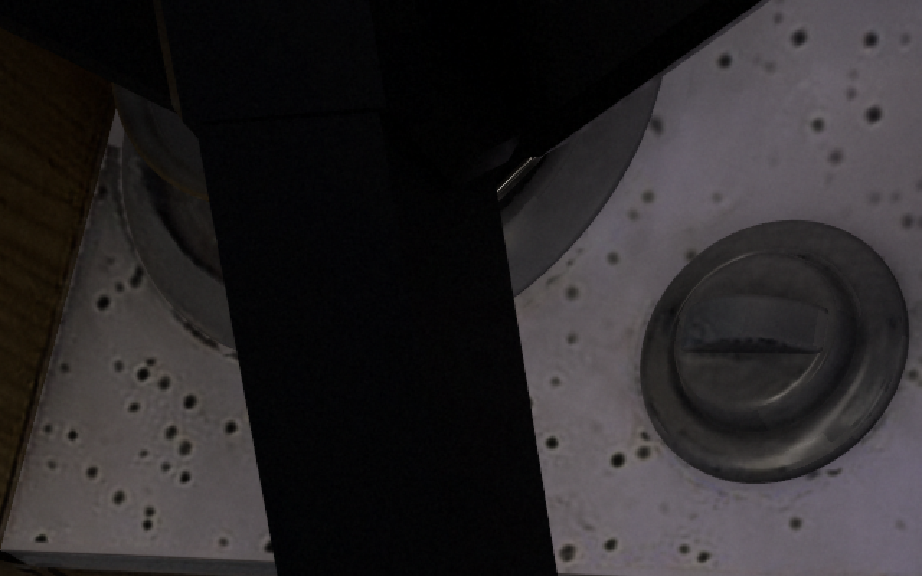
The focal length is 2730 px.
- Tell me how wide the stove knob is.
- approx. 5.6 cm
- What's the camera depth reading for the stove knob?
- approx. 52.1 cm
